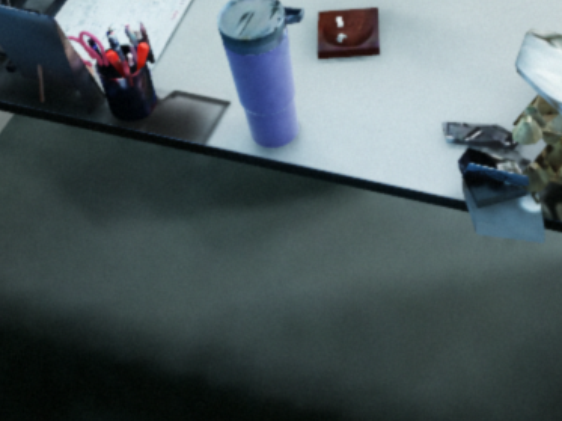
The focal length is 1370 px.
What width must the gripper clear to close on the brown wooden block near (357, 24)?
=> approx. 0.10 metres
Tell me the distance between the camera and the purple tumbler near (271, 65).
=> approx. 2.02 metres
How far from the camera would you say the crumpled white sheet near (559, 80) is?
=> approx. 1.92 metres
